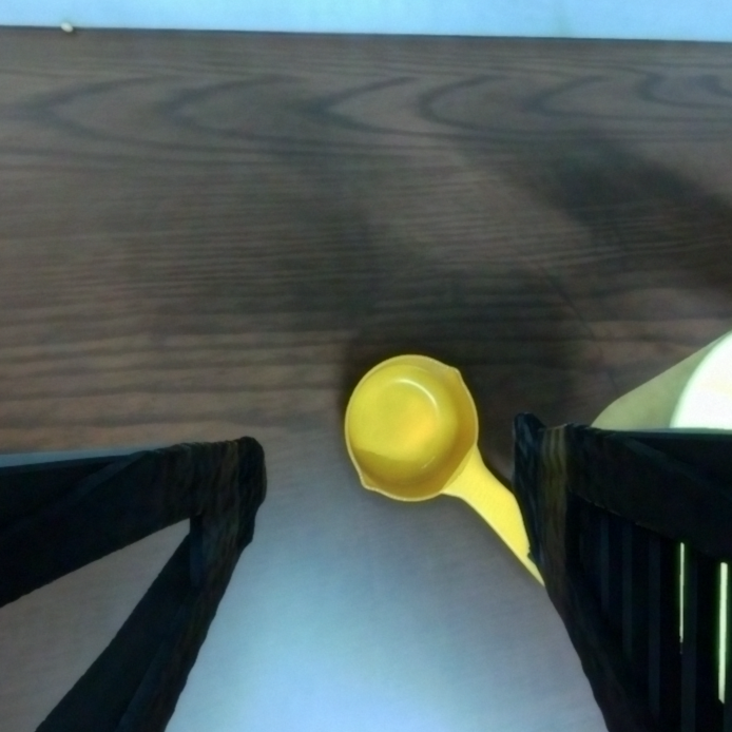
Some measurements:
Pixel 49,141 appears at a camera distance of twenty-four centimetres.
From the viewpoint of this photo, pixel 641,353 is twenty-two centimetres away.
Relative to the camera, the yellow scoop located at 434,421 sits at a depth of twenty centimetres.
Pixel 7,183 has a depth from the camera of twenty-three centimetres.
